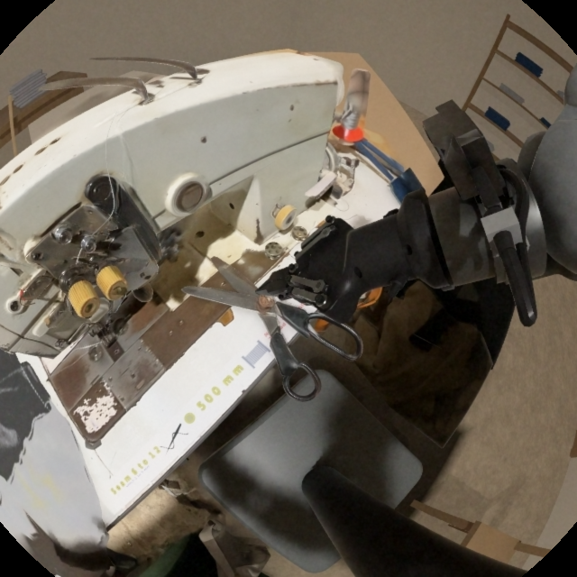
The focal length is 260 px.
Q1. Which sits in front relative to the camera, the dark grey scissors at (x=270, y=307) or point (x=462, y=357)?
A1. the dark grey scissors at (x=270, y=307)

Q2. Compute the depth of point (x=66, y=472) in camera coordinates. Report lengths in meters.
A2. about 0.177 meters

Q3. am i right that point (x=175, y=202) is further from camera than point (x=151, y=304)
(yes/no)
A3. no

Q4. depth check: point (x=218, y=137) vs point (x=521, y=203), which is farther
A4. point (x=218, y=137)

